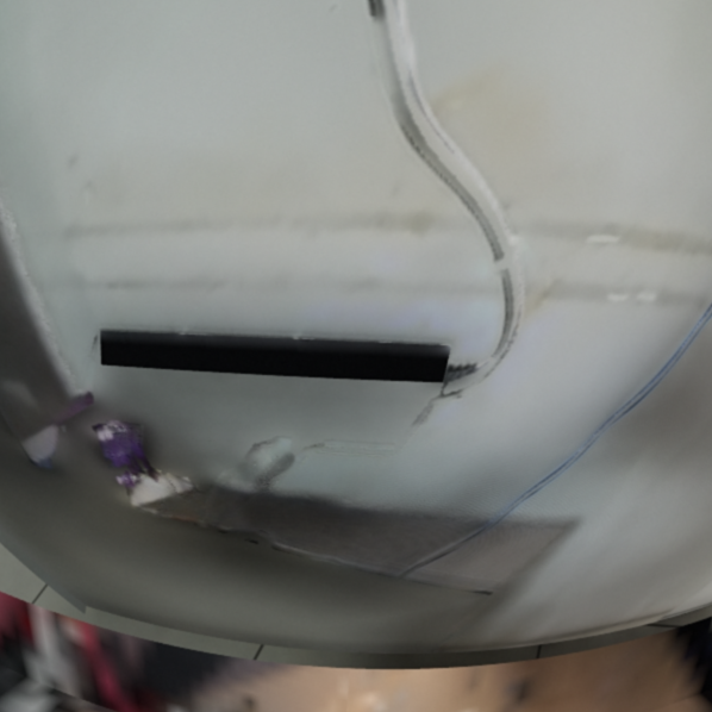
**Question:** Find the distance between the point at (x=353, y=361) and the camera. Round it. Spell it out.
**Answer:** thirty-one centimetres

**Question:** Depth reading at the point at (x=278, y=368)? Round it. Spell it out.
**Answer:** thirty-one centimetres

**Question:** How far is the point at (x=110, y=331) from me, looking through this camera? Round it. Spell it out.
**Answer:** thirty centimetres

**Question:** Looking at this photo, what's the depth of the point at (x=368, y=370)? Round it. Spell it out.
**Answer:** thirty-one centimetres

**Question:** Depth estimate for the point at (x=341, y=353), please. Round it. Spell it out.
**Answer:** thirty centimetres

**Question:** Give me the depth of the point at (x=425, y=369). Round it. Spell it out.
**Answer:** thirty-one centimetres

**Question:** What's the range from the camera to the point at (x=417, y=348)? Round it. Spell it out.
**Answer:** thirty centimetres

